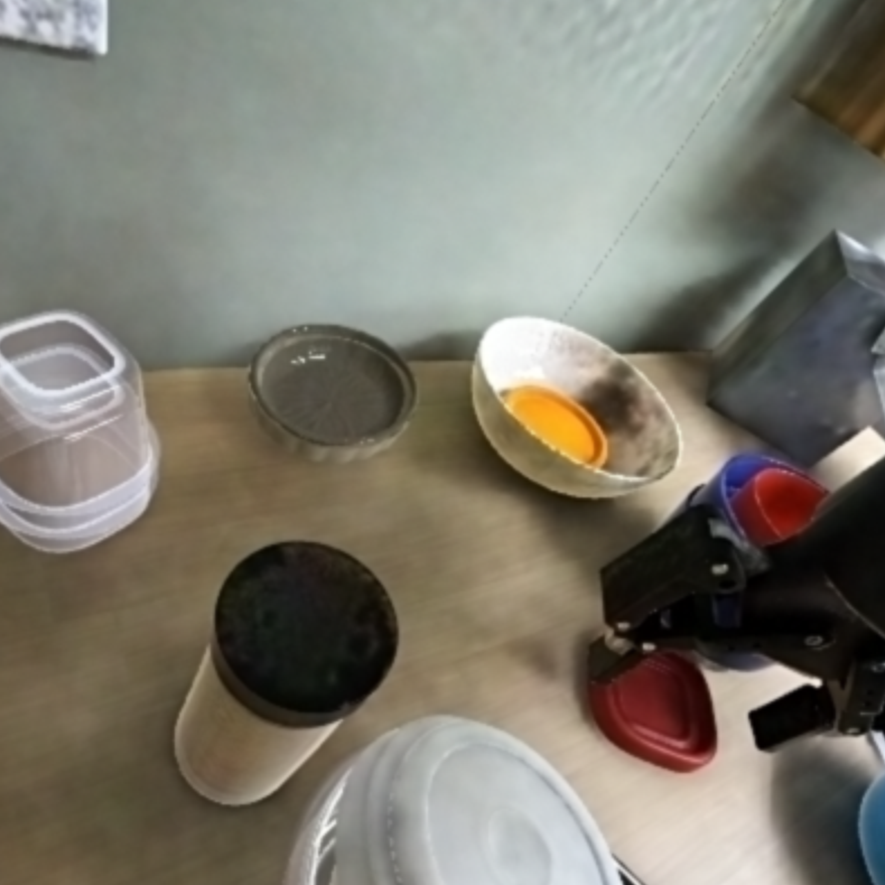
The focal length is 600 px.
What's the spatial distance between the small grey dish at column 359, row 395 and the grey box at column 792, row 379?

~36.6 centimetres

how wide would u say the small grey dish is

Roughly 9.9 centimetres.

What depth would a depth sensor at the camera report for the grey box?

48.4 centimetres or so.

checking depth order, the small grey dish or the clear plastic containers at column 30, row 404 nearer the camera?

The clear plastic containers, it seems.

